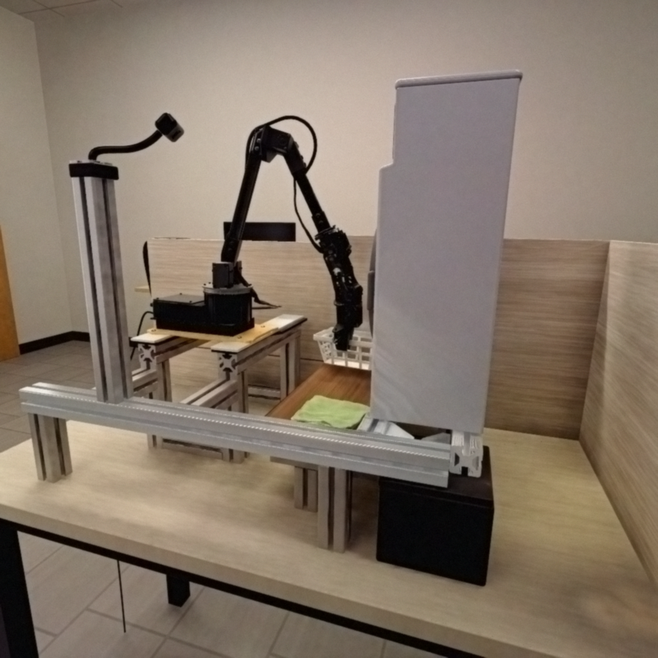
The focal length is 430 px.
Compare the depth of the white basket at (323, 333) and the washing machine at (466, 155). Which is farther?
Answer:
The white basket
I'm checking: point (414, 184) further than 1400 millimeters from the camera? Return a boolean.
Answer:
False
Relative to the camera, is point (228, 500) farther off than point (259, 565)? Return a boolean.
Answer:
True
What's the camera's distance to point (594, 477)? Measure in mm.
Answer:
802 millimeters
How far off is the washing machine at (466, 155) from point (259, 565)? Measure in mm.
Answer:
588 millimeters
depth check: point (277, 272) vs point (72, 560), which is farther
Answer:
Point (72, 560)
